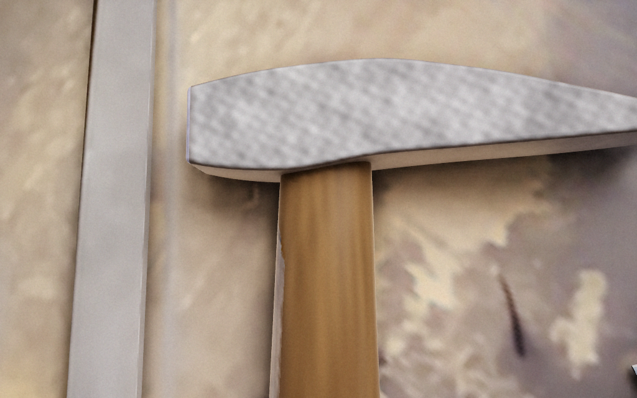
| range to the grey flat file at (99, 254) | 0.170 m |
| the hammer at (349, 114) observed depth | 0.151 m |
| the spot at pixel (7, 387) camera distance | 0.175 m |
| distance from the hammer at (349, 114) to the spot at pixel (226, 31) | 0.059 m |
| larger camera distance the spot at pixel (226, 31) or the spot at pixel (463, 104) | the spot at pixel (226, 31) |
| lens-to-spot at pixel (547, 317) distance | 0.169 m |
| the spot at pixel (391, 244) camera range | 0.174 m |
